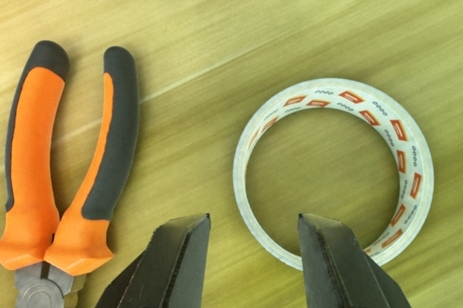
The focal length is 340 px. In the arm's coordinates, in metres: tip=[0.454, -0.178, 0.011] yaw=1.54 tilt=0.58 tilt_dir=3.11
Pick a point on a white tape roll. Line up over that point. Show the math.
White tape roll: at (399, 232)
Spot straight below the gripper: (254, 221)
Gap right in the image ≈ 0.058 m
Gap up in the image ≈ -0.005 m
Image right, in the arm's axes = (cos(yaw), sin(yaw)) = (cos(1.54), sin(1.54)) = (0.031, 1.000)
Image up, in the arm's axes = (-sin(yaw), cos(yaw)) = (-1.000, 0.031)
Move = gap right × image right + gap up × image up = 0.058 × (0.031, 1.000) + (-0.005) × (-1.000, 0.031) = (0.007, 0.058) m
New position = tip + move = (0.454, -0.178) + (0.007, 0.058) = (0.461, -0.120) m
Distance to move = √(0.007² + 0.058²) = 0.058 m
Lined up already (within 0.02 m)? 0.058 ≥ 0.02, so no
